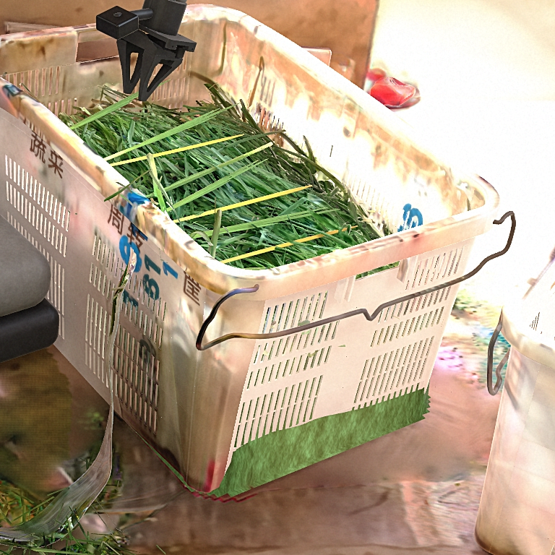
Under 1 meter from the camera, the translucent twisted strip seen at (86, 488)? -> Nope.
depth of the white plastic crate seen at (392, 154) -> Around 2.03 meters.
Which has more distance from the camera: the crumpled red bag seen at (394, 96) or the long green leaf seen at (267, 221)? -> The crumpled red bag.
